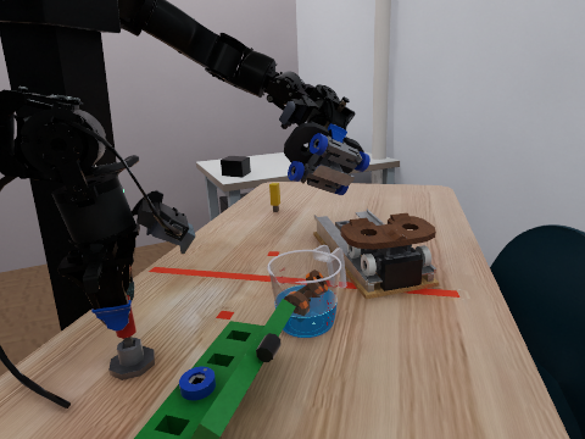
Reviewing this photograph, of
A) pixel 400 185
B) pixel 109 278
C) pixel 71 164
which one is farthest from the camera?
pixel 400 185

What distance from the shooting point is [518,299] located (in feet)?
2.07

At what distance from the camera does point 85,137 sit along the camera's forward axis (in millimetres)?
350

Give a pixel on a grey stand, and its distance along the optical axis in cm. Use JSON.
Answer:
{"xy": [144, 356], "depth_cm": 45.4}

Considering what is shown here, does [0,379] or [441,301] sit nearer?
[0,379]

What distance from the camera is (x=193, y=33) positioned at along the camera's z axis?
29.39 inches

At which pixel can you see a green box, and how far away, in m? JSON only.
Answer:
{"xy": [180, 417], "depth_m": 0.339}

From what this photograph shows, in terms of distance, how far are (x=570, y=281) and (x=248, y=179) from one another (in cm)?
133.4

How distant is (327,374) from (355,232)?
230 mm

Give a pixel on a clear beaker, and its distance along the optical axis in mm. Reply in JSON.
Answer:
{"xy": [285, 281], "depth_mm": 525}

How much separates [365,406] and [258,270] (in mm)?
333

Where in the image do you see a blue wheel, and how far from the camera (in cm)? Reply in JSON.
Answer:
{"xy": [204, 383], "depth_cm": 35.9}

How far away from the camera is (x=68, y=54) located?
565 millimetres

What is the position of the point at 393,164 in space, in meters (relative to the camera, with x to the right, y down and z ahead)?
(0.519, -0.285, 1.984)

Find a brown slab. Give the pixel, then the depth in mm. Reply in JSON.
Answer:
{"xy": [390, 245], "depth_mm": 557}

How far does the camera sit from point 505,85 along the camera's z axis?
4.522ft

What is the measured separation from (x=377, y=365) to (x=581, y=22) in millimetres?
1269

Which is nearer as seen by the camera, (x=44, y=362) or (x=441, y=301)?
(x=44, y=362)

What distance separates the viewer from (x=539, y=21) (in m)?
1.23

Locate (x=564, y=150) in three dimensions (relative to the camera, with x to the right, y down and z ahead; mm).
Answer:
(883, -223, 1221)

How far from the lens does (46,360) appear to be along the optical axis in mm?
472

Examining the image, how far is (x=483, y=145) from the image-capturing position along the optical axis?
4.950 feet
